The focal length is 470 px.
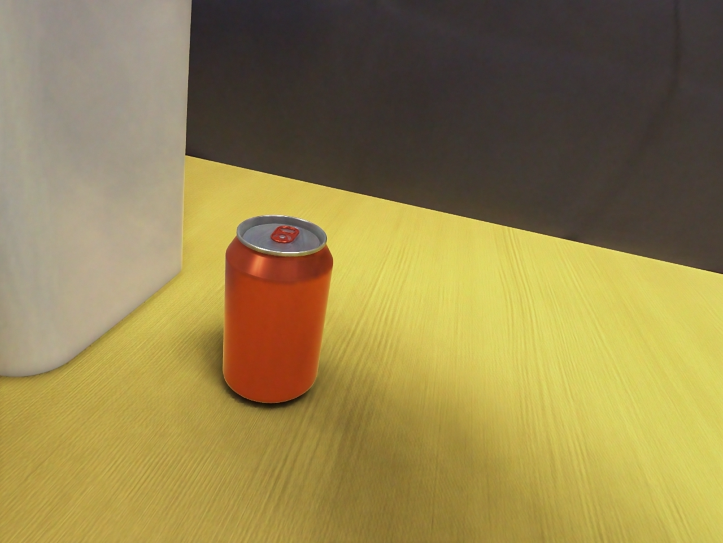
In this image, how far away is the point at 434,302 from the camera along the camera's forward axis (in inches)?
18.48

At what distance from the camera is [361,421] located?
1.031 ft

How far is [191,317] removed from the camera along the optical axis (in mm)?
385

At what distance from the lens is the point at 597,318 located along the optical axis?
0.495 m

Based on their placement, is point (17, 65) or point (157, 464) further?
point (157, 464)

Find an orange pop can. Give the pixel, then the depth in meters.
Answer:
(260, 293), 0.266 meters

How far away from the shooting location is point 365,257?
53.5 centimetres

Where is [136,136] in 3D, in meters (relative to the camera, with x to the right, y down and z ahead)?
(-0.155, -0.093, 0.321)

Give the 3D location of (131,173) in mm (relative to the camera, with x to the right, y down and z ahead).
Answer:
(-161, -68, 328)

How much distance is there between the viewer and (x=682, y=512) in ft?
0.950

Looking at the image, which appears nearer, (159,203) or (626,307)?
(159,203)

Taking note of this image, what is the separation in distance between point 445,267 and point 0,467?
43.0 cm

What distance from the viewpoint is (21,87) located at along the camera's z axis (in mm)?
228

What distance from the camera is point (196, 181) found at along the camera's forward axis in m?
0.662

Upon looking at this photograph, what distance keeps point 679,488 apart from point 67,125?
1.435ft

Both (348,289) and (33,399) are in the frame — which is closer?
(33,399)

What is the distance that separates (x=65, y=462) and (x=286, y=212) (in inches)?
16.04

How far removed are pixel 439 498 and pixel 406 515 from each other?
0.079ft
